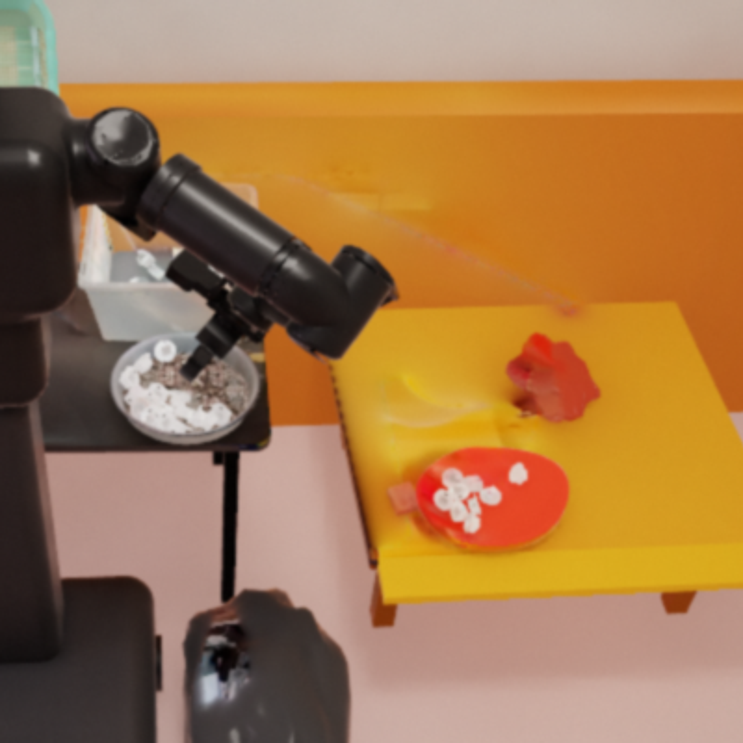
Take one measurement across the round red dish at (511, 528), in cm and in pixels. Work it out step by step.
True size ≈ 26.0 cm
Opposite edges: (416, 498), (568, 498)
Apparent size = 568 - 416 = 152 px
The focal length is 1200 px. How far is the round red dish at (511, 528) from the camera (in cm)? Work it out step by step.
Depth = focal length · true size / apparent size = 1200 · 26.0 / 152 = 205.3 cm
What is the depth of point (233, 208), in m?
1.352
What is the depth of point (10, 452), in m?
1.585
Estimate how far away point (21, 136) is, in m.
1.300
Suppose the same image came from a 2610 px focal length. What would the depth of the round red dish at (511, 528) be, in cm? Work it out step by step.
Depth = focal length · true size / apparent size = 2610 · 26.0 / 152 = 446.4 cm
